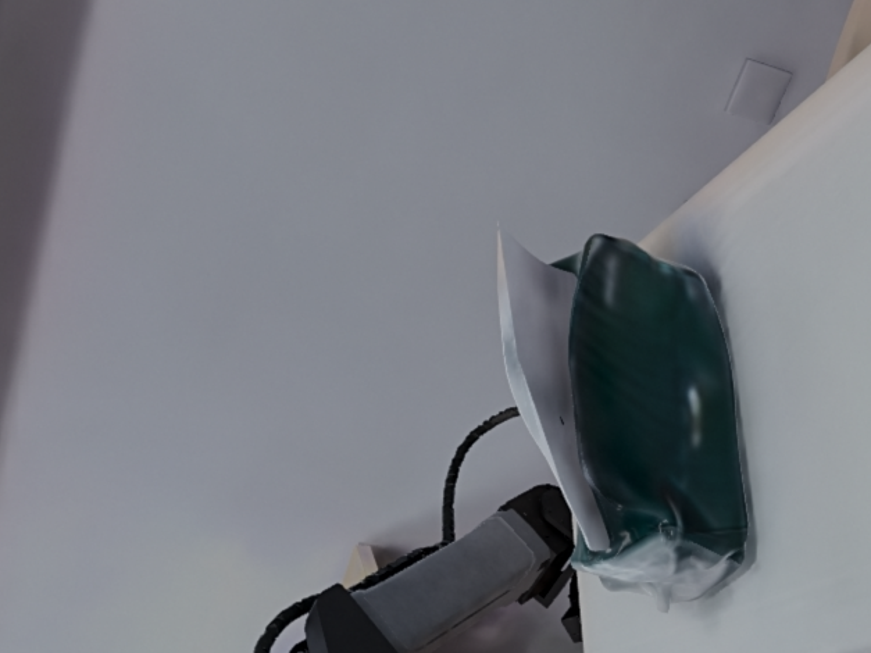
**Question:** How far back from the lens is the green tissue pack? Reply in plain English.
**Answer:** Roughly 49.1 centimeters.

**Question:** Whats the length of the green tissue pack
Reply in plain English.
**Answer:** around 17.8 centimeters

